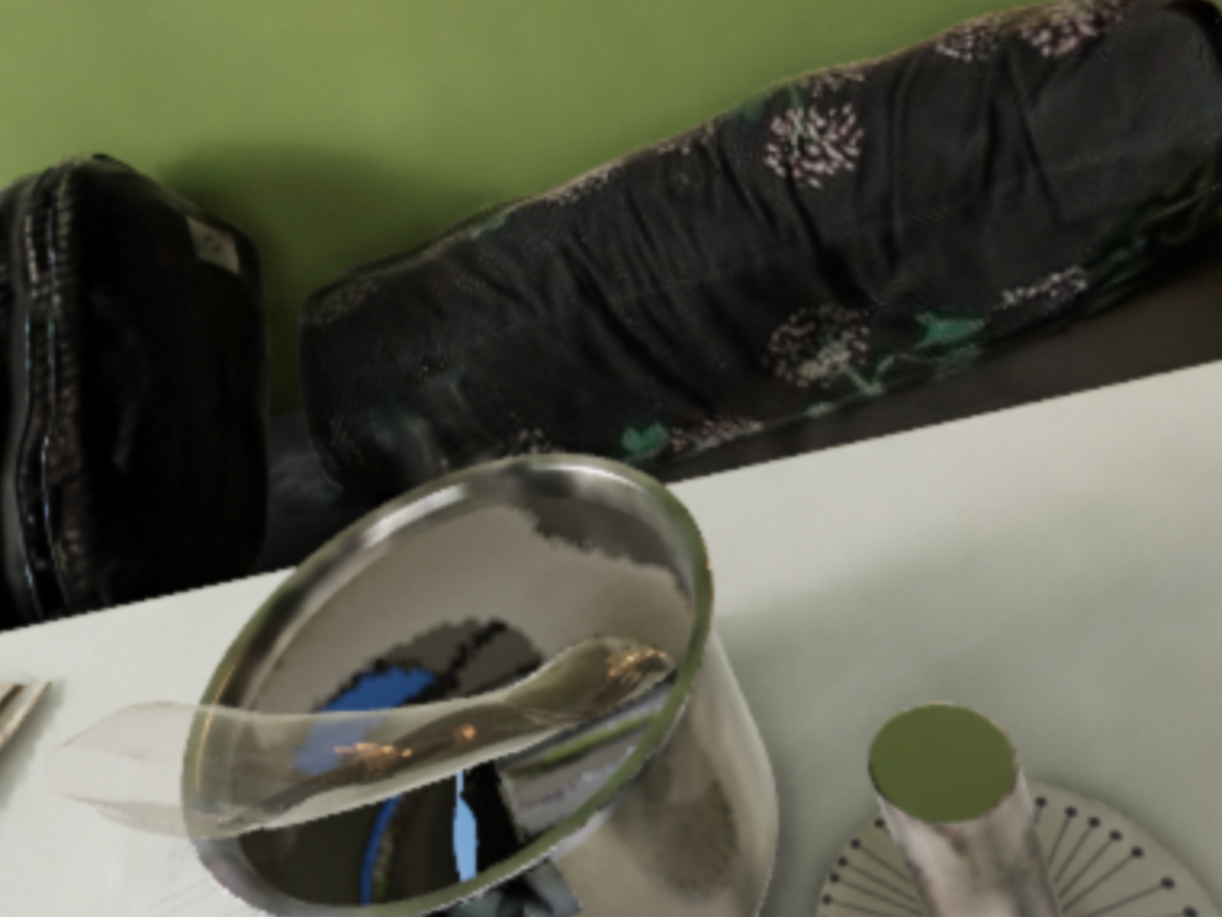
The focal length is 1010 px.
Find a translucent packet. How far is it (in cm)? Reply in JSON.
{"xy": [384, 757], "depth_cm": 29.1}
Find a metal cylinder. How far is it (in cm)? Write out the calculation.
Location: (959, 879)
Opposite edges: (910, 882), (1041, 838)
Apparent span = sqrt((1041 - 910)^2 + (882 - 838)^2) = 138 px
Physical span ≈ 3.2 cm
Distance from the camera = focal length * physical span / apparent span = 1010 * 3.2 / 138 = 23.4 cm
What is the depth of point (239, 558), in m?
0.892
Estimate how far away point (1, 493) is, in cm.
82.0
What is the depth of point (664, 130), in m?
1.002
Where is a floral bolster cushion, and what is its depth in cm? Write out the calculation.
Location: (506, 349)
Opposite edges: (732, 106), (841, 398)
Apparent span = sqrt((841 - 732)^2 + (398 - 106)^2) = 312 px
Physical span ≈ 27.1 cm
Distance from the camera = focal length * physical span / apparent span = 1010 * 27.1 / 312 = 87.7 cm
